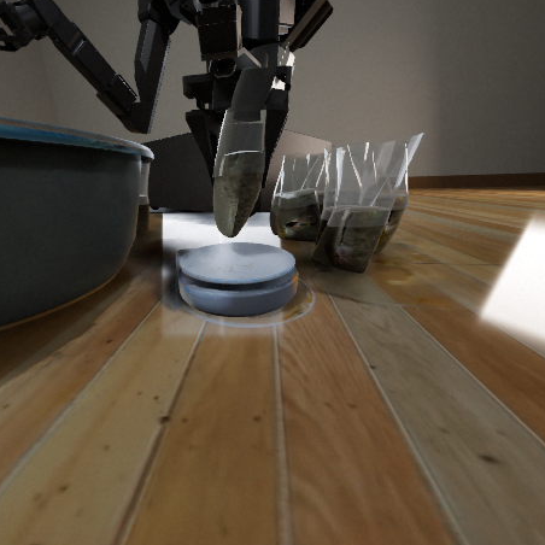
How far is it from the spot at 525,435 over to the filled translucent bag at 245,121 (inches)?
10.9in
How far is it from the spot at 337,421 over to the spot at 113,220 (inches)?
10.5in
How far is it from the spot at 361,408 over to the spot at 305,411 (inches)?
1.3in
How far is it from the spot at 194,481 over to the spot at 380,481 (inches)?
3.3in
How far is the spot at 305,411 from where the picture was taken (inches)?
5.7in
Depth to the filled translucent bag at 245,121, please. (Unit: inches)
8.0in
